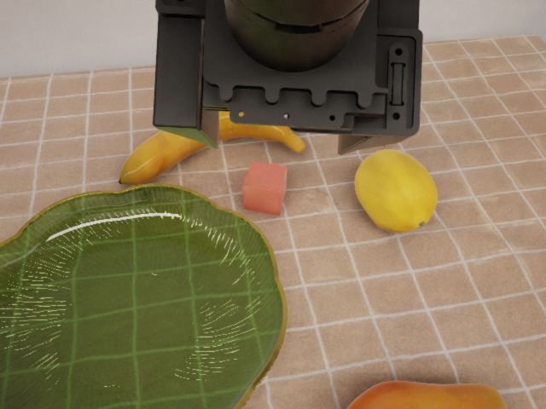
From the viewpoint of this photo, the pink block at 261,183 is 50.5 centimetres away.
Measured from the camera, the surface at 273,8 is 17.1 centimetres away.
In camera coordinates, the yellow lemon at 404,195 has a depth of 47.0 centimetres.
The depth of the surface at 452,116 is 63.2 centimetres.
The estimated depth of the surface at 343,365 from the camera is 42.2 centimetres.
